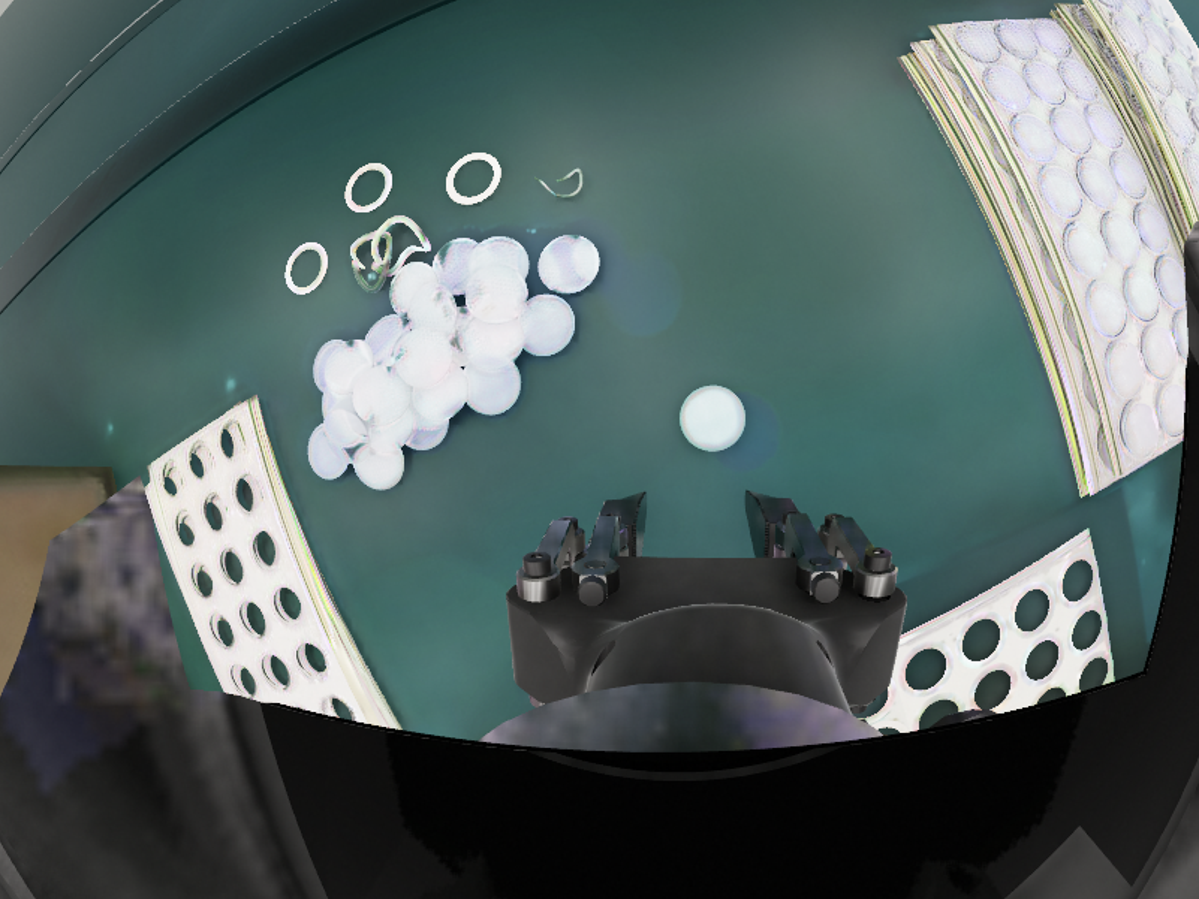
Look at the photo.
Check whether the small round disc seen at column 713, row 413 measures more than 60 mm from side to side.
Nope
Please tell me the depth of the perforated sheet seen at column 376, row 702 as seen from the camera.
The camera is 279 mm from the perforated sheet seen at column 376, row 702.
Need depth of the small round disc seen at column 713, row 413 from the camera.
Somewhere near 276 mm.
